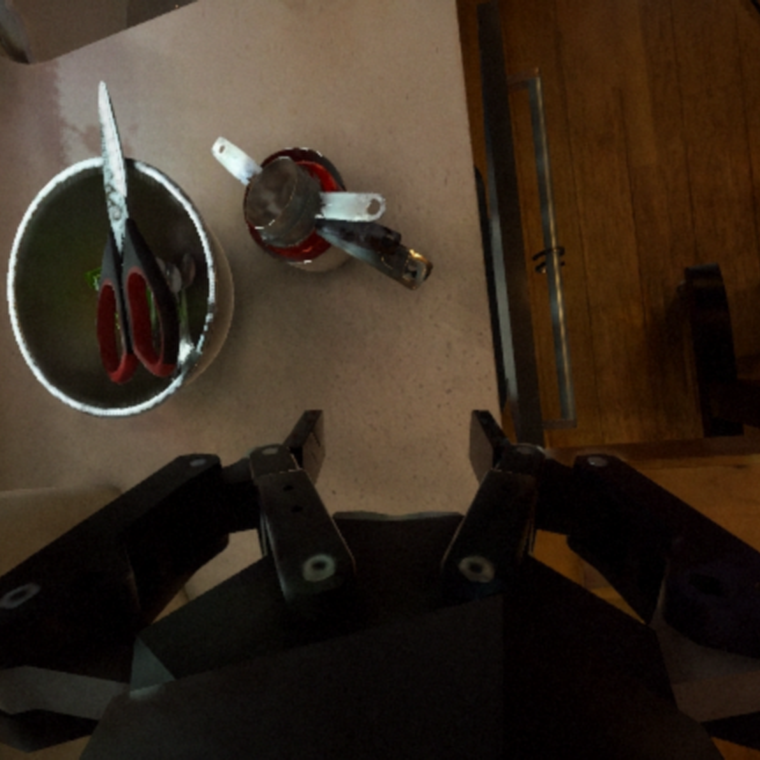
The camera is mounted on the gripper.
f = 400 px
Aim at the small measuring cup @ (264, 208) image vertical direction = up
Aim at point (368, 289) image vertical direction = up
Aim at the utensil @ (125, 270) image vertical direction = up
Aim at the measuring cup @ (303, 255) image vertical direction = up
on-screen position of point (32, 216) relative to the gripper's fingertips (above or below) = above
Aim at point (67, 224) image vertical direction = up
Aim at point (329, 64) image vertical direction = up
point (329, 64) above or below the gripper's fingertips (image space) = above
